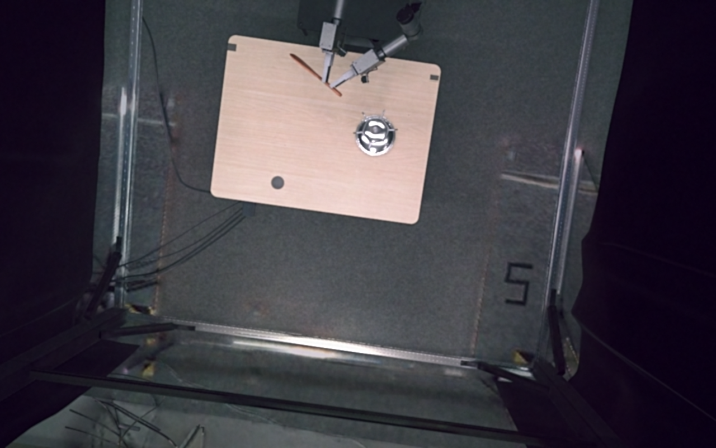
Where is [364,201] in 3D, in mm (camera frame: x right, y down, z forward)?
(24, -86, 2143)

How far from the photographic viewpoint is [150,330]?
2.771m

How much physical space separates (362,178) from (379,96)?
314 millimetres

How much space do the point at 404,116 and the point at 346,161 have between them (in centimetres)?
27.3

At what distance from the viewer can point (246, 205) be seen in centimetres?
287.4

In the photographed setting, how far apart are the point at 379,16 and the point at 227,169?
3.188 ft

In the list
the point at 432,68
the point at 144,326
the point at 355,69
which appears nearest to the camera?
the point at 355,69

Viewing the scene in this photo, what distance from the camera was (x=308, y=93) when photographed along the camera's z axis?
83.08 inches

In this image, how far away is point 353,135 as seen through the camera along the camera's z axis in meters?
2.120

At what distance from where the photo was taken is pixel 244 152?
84.16 inches

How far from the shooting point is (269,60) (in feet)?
6.898

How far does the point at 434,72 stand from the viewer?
209.0 centimetres

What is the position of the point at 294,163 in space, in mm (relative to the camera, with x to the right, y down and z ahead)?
(-241, -230, 2136)

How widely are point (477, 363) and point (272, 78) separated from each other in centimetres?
173.3

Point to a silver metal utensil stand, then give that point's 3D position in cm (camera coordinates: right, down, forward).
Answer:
[370,130], at (3.7, -28.4, 172.2)

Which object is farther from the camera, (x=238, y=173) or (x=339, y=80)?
(x=238, y=173)

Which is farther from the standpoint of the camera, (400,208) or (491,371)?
(491,371)

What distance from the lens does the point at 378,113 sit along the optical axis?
6.922ft
